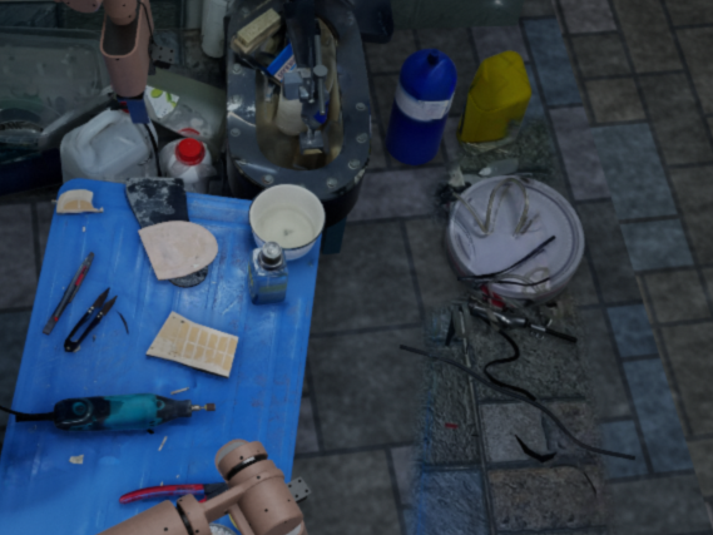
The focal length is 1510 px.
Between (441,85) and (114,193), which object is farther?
(441,85)

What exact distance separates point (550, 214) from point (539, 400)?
1.247 ft

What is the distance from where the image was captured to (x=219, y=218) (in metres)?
2.380

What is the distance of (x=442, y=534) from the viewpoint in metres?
2.685

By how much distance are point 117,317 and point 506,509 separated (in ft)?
2.798

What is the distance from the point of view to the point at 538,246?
293.8cm

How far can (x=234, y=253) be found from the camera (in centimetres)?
235.1

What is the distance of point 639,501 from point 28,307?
1.182 metres

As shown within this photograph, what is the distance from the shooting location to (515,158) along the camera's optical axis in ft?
10.207

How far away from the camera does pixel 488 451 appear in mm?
2775

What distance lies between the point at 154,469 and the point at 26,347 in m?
0.272

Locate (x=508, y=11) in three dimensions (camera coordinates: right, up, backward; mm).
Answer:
(324, 547, -3244)

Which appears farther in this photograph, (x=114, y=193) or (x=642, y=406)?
(x=642, y=406)

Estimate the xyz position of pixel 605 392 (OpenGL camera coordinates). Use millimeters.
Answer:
(469, -236, -2863)

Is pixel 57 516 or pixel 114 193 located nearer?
pixel 57 516

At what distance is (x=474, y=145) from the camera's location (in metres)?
3.065

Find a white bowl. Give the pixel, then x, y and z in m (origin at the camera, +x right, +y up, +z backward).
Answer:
(281, 214), at (-0.119, 0.083, -2.389)

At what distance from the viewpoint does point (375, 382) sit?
2819 mm
